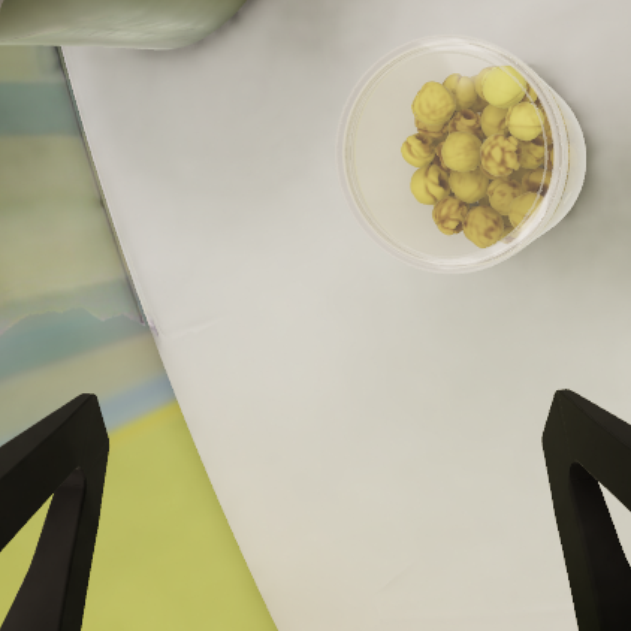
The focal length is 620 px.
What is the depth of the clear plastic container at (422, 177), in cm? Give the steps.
Physical size ≈ 9.7 cm
Edge pixels: (452, 34), (452, 273)
Apparent size = 273 - 34 = 239 px
Distance from the camera = focal length × physical size / apparent size = 620 × 9.7 / 239 = 25.2 cm
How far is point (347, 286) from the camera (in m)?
0.410
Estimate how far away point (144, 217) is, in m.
0.488
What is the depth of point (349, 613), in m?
0.465
